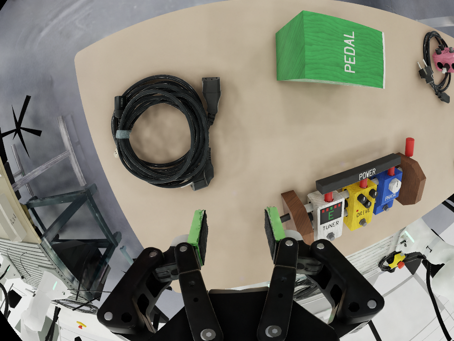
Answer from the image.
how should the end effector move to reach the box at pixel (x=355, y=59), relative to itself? right 5.2 inches, then up 5.5 inches, then forward 2.5 inches
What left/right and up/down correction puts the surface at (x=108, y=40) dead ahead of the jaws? left 7.6 inches, then up 7.7 inches
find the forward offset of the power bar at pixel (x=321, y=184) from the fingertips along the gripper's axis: 4.8 inches
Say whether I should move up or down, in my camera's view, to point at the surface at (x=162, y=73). up
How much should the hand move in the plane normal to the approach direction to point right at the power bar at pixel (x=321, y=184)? right 5.4 inches, then down 1.5 inches
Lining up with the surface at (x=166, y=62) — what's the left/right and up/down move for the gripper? left 3.7 inches, then up 5.6 inches
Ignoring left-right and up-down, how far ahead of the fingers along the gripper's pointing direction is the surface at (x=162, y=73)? 6.0 inches
